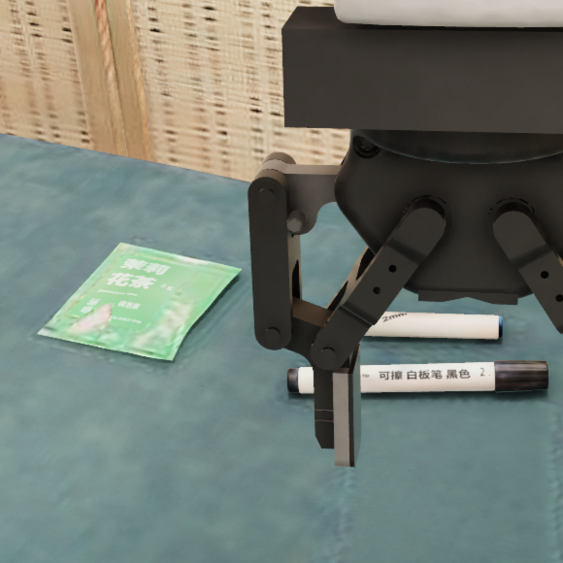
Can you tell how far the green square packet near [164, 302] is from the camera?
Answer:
roughly 80.8cm
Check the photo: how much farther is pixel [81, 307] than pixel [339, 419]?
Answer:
roughly 37.8cm
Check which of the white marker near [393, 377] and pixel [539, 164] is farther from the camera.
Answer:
the white marker near [393, 377]
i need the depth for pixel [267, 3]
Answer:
roughly 121.7cm
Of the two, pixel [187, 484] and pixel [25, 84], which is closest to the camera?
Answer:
pixel [187, 484]
